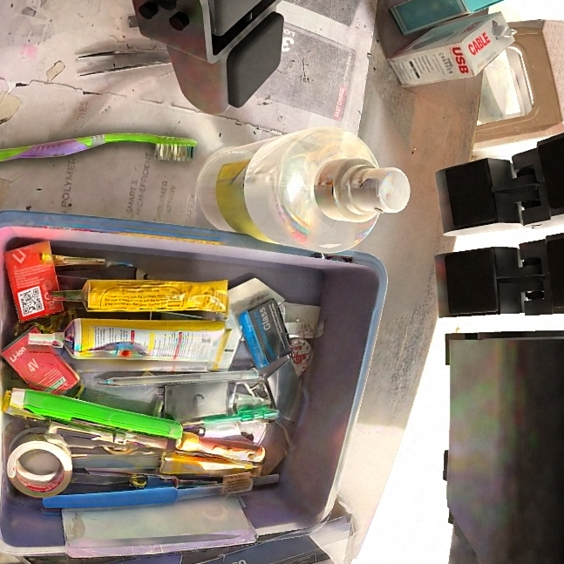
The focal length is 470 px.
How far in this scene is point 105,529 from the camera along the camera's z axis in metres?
0.305

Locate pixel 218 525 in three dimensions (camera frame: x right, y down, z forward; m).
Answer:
(-0.050, 0.197, 0.343)

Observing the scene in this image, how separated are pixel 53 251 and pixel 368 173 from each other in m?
0.224

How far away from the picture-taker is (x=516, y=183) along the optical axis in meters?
0.146

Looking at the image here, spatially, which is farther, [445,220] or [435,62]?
[435,62]

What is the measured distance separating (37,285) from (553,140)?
0.999ft

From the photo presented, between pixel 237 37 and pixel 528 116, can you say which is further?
pixel 528 116

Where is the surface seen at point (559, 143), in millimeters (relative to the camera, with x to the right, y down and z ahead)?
(84, -44, 123)

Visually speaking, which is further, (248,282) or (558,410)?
(248,282)

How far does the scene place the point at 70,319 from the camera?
0.315 meters

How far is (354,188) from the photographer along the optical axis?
0.211m

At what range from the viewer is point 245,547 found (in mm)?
393

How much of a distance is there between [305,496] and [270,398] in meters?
0.096

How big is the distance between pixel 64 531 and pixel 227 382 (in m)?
0.180

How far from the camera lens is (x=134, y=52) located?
0.997 ft

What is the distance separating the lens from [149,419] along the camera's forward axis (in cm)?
34.0

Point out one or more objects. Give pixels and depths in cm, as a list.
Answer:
- toothbrush [183,153]: 32.9 cm
- clear spray bottle [285,196]: 23.0 cm
- yellow tube [134,299]: 31.0 cm

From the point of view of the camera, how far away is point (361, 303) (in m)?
0.367
